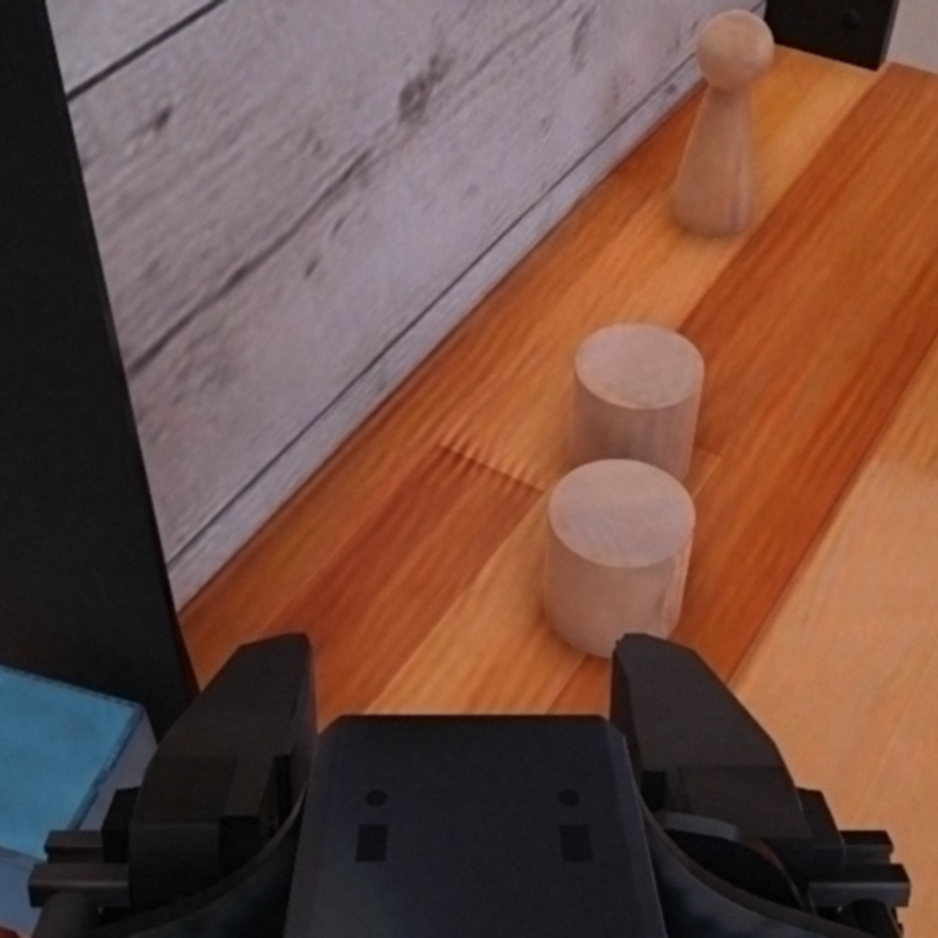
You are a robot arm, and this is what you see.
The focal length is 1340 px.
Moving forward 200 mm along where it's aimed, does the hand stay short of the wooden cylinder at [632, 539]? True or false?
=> false
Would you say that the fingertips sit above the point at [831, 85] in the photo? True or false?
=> false
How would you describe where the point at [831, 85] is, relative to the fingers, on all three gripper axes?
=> 121 mm right / 57 mm up / 280 mm forward
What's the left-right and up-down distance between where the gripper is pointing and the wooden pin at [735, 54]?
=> 70 mm right / 75 mm up
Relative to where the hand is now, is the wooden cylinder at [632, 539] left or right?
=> right
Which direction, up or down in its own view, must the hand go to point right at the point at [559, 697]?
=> down
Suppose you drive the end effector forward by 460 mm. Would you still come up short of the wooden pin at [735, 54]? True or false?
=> false
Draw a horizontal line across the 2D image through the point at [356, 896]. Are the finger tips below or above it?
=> above
